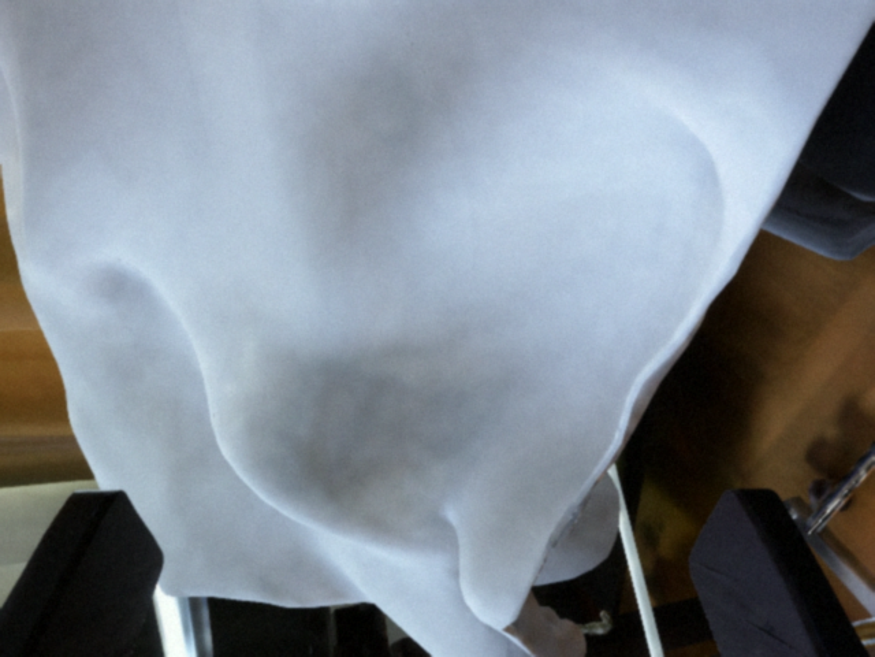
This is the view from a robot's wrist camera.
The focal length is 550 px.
Measured along the approach axis, the fingertips are short of point column 56, row 100 by 2 centimetres.
The TCP must translate sideways to align with point column 56, row 100, by 5 centimetres left.
Horizontally, point column 253, row 169 is offset from the gripper to the left.
The distance from the fingertips to point column 528, row 229 is 4 centimetres.
